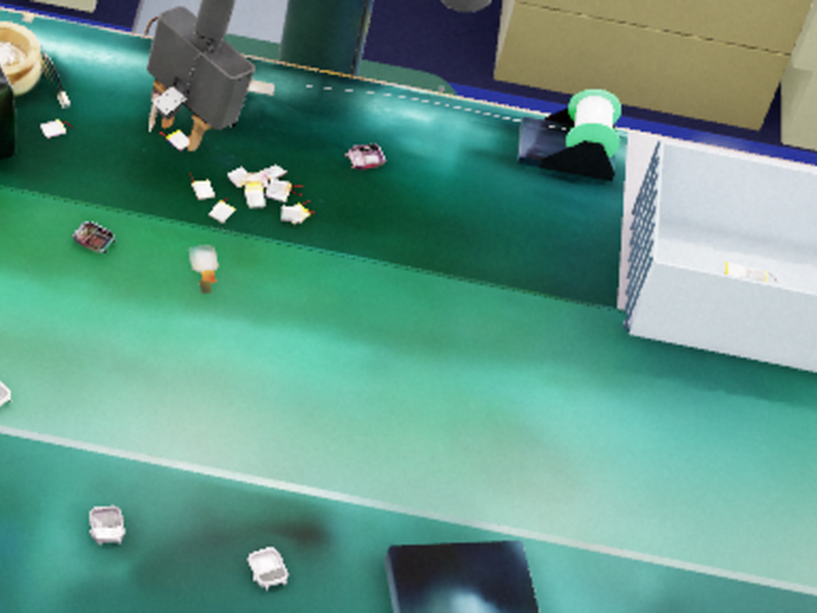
The solder wire holder — how wide is it in reality?
0.3 feet
